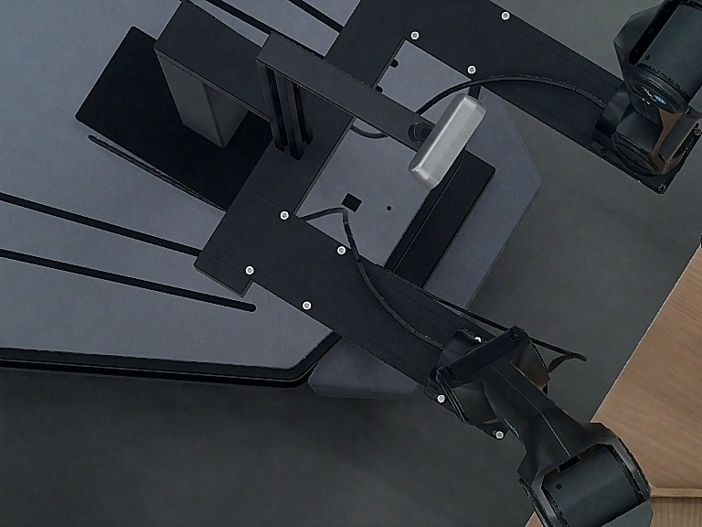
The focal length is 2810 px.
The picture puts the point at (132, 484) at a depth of 362 cm.
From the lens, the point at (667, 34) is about 249 cm away.
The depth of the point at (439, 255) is 338 cm.
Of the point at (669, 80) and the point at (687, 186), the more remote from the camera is the point at (687, 186).
